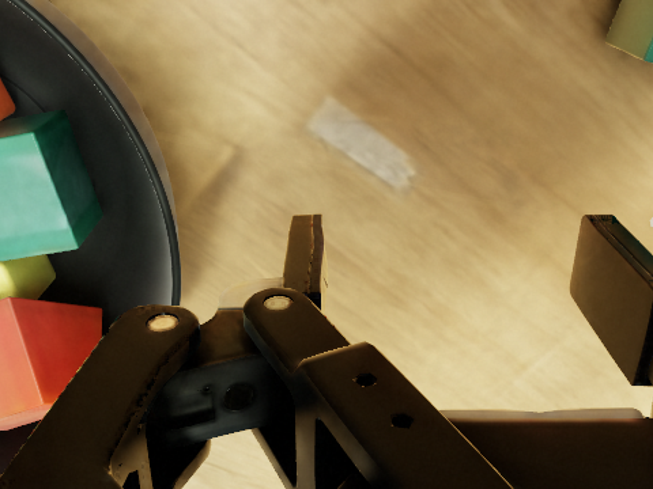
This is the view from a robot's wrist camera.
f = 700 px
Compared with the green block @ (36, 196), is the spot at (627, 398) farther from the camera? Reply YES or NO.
YES
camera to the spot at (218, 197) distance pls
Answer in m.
It's roughly 0.246 m from the lens.
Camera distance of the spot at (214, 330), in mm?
119 mm or so.
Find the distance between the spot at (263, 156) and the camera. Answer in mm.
Close to 239 mm.
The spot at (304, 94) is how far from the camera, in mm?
The camera is 230 mm from the spot at (304, 94).
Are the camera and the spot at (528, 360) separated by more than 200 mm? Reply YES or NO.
YES
